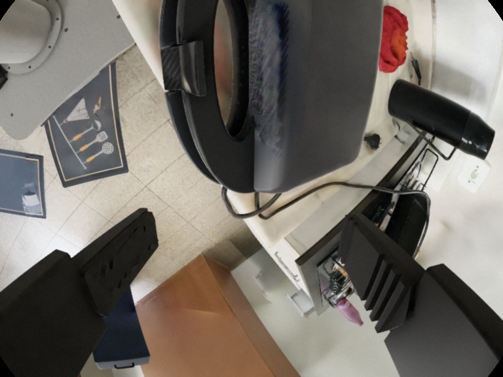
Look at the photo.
camera to the black cord at (240, 216) distance pls roughly 240 mm
Quick sanity check: is the black thermos flask at (424, 111) closer than 720 mm to the end effector tips? yes
Align with the dark grey sandwich grill at (276, 128): left or right? right
what sideways move puts the gripper in line with the black cord at (240, 216)? 17 mm to the left
